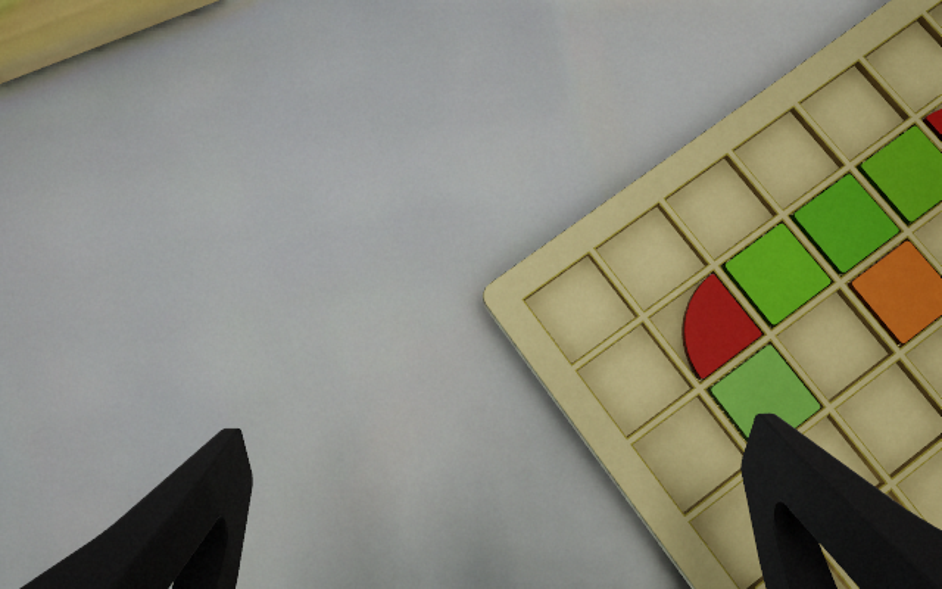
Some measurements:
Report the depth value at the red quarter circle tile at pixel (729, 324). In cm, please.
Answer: 24.1
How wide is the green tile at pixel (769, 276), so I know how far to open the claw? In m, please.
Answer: 0.025
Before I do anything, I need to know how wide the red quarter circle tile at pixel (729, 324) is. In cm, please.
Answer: 2.3
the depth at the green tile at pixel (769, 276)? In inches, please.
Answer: 9.6
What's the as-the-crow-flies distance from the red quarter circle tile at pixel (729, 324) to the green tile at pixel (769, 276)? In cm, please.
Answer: 2.1
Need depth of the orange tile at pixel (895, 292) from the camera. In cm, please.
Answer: 24.3
